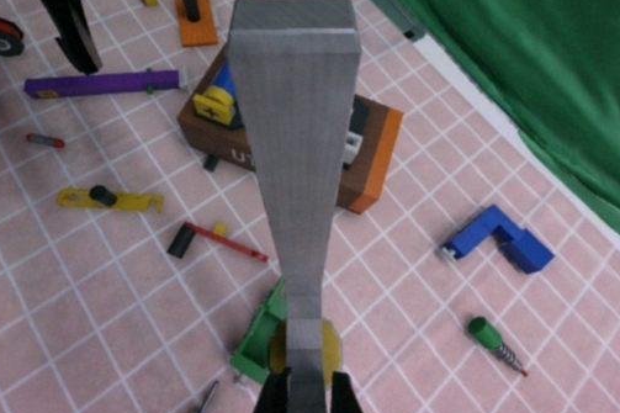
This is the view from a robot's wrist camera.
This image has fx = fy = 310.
Looking at the fingertips, which is closer: the long purple bar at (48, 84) or the lever?
The lever.

In 3D, how far are the fingertips from the screw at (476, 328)? Use cm.
28.2 cm.

Checking alignment with the orange board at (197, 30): does the arm go left or right?
Left.

